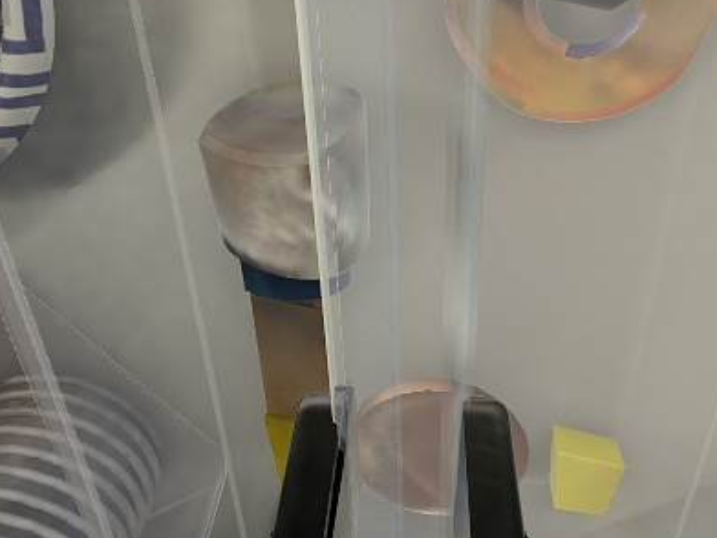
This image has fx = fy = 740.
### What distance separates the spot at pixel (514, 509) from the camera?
8.6cm

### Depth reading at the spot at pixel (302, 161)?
20.4cm

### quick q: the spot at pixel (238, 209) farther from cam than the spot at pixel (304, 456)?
yep

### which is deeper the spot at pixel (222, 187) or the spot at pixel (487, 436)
the spot at pixel (222, 187)

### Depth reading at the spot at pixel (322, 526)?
8.5cm

